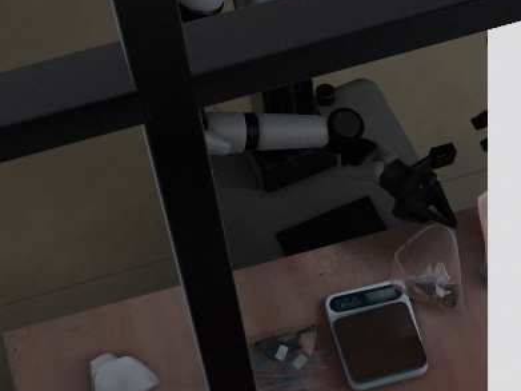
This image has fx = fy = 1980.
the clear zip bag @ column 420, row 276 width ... 0.11 m
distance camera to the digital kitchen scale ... 3.23 m
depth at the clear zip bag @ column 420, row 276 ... 3.20 m
